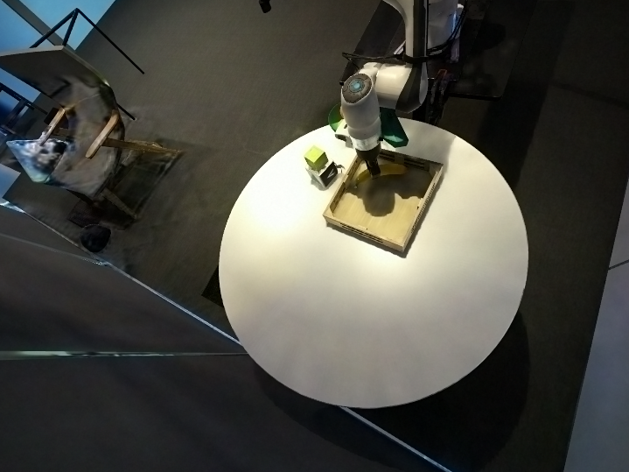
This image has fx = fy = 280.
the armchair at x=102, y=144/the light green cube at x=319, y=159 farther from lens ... the armchair
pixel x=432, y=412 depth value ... 129 cm
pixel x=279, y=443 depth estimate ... 81 cm
